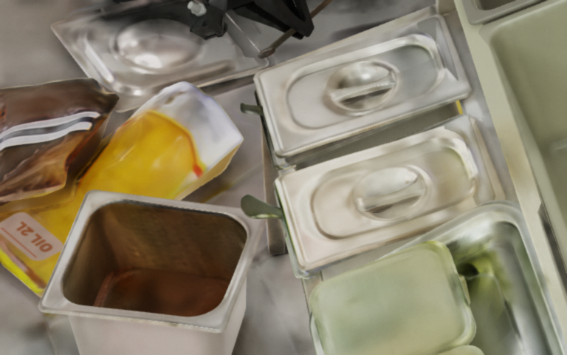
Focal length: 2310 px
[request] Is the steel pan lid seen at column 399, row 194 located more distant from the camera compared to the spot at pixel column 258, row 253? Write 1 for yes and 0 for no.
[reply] 0
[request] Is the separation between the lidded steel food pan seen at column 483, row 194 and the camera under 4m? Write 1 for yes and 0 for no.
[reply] 1
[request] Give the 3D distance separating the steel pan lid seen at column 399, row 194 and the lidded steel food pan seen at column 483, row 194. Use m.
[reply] 0.07m.
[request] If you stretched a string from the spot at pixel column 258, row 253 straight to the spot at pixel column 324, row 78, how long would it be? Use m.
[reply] 0.26m.
